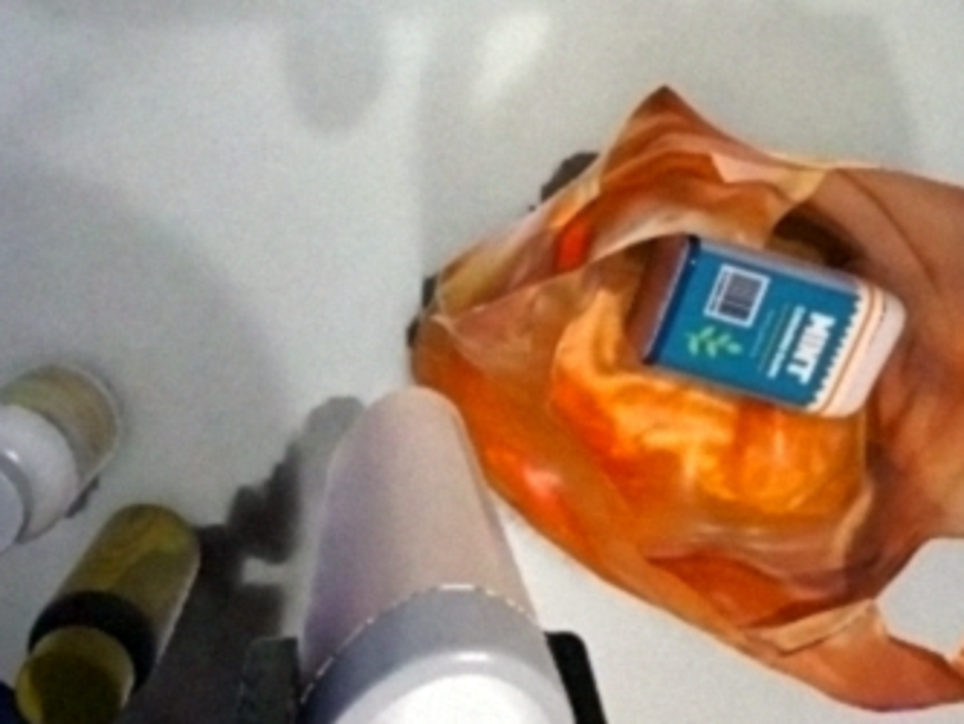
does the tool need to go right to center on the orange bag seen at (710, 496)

Yep

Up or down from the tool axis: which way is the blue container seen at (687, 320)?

For pointing at the blue container seen at (687, 320), the required vertical shift in the gripper's own frame is down.

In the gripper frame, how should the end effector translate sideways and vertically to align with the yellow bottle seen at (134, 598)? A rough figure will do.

Aligning the claw with the yellow bottle seen at (134, 598) in the end effector's frame takes 0.10 meters to the left and 0.14 meters down.

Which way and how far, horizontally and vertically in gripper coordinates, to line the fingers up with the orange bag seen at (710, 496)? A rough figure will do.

The sideways and vertical offset from the gripper's axis to the orange bag seen at (710, 496) is 0.15 meters to the right and 0.14 meters down.

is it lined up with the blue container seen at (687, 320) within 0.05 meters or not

Nope

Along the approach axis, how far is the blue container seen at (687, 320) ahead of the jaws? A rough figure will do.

The blue container seen at (687, 320) lies ahead of the gripper tips, along the gripper axis, by 0.22 meters.

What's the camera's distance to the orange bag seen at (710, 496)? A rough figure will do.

Looking through the camera, the orange bag seen at (710, 496) is about 0.40 meters away.

